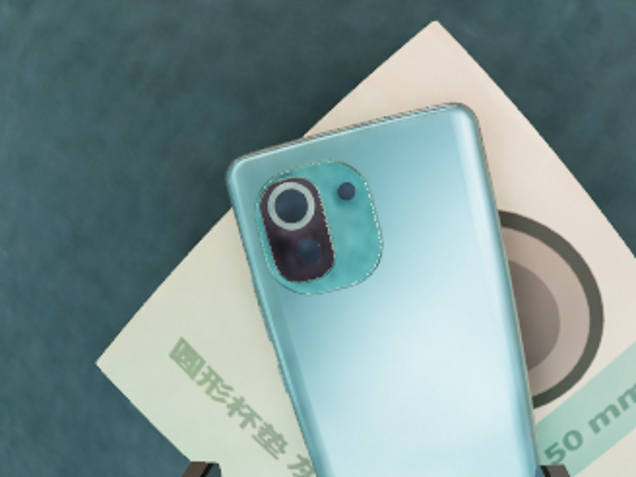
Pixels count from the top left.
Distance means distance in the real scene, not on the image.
The straight-line distance between the spot at pixel (627,258) and the spot at pixel (220,338) is 131mm.
In camera coordinates, the spot at pixel (264,80) has a depth of 264mm.
In this image, the depth of the smartphone at pixel (427,353) is roughly 157mm.
